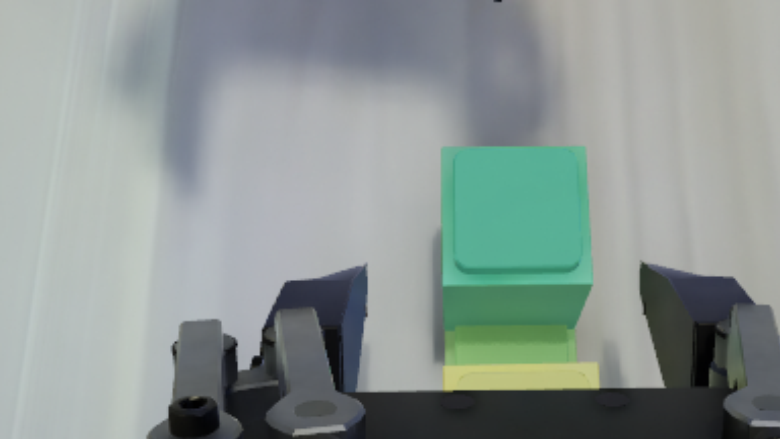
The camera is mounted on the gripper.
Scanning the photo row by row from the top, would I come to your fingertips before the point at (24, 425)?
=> Yes.
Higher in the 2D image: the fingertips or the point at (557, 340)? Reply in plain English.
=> In the 2D image, the fingertips appear higher than the point at (557, 340).
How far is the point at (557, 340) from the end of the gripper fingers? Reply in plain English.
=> The distance from the fingertips to the point at (557, 340) is 3.2 cm.
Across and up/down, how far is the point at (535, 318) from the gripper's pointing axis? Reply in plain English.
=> To center the point at (535, 318) on the tool axis, the gripper moves 0.8 cm to the right and 1.6 cm down.
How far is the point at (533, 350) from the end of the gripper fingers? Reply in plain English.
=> The distance from the fingertips to the point at (533, 350) is 3.0 cm.
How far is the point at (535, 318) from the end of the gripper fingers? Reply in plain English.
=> The distance from the fingertips to the point at (535, 318) is 2.2 cm.
